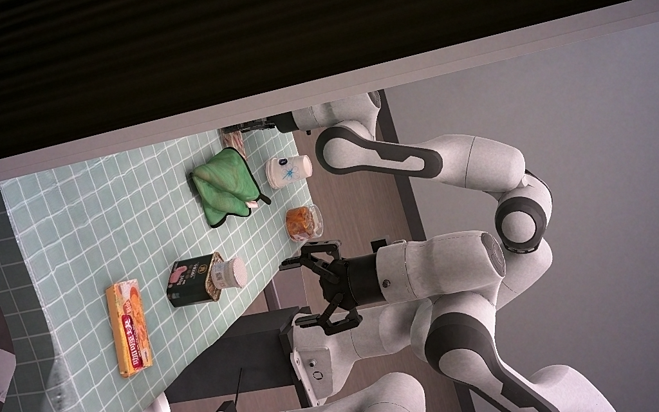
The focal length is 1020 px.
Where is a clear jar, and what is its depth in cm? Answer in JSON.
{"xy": [291, 219], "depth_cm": 246.0}
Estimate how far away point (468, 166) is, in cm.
208.2
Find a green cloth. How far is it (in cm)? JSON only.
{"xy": [222, 181], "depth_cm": 204.2}
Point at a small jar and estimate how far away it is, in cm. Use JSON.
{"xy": [222, 272], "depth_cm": 184.8}
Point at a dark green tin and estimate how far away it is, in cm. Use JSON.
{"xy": [193, 273], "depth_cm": 187.3}
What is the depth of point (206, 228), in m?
2.078
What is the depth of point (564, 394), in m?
1.564
